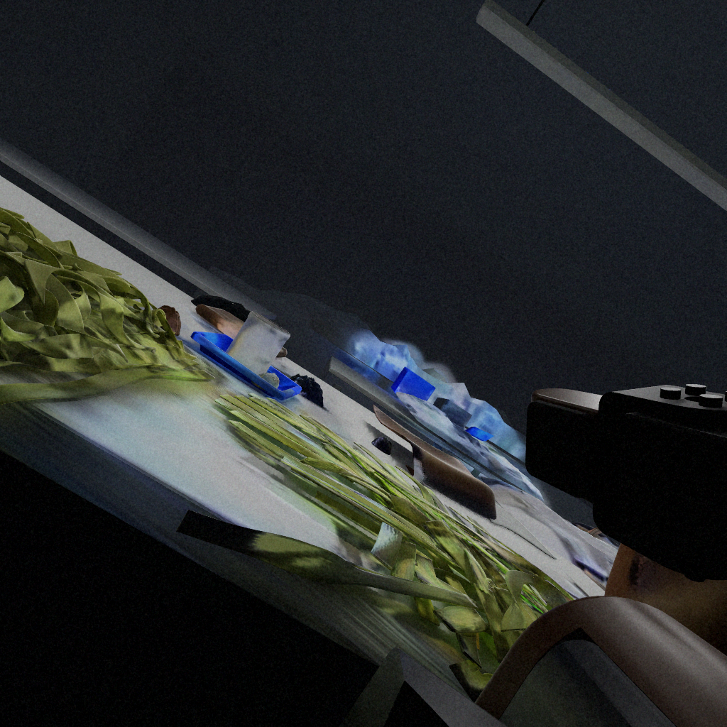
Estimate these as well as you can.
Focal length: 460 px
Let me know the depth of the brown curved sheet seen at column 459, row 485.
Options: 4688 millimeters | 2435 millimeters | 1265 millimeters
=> 1265 millimeters
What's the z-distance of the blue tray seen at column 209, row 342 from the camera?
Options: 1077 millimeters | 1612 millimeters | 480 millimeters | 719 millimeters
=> 1077 millimeters
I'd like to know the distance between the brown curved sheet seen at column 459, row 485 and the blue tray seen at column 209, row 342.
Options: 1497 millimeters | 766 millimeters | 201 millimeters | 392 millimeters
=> 766 millimeters
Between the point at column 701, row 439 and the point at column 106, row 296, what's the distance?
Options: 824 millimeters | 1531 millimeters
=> 824 millimeters
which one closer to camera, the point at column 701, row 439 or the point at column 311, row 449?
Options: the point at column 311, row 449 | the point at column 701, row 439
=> the point at column 701, row 439
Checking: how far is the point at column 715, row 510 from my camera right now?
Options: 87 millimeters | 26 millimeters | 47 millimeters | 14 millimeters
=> 87 millimeters
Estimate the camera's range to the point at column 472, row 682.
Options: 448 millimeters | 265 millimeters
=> 448 millimeters
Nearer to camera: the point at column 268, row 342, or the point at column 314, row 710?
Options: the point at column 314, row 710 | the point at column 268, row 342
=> the point at column 314, row 710
